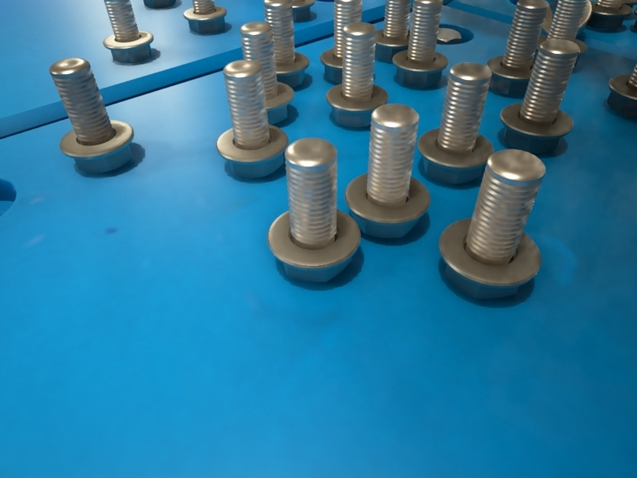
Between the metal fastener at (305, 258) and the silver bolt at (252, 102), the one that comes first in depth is the metal fastener.
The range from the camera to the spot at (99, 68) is 12.1 inches.
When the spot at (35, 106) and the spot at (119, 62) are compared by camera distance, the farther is the spot at (119, 62).
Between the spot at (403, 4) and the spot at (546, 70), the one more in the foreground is the spot at (546, 70).
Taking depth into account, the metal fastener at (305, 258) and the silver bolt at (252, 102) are 3.0 inches apart.
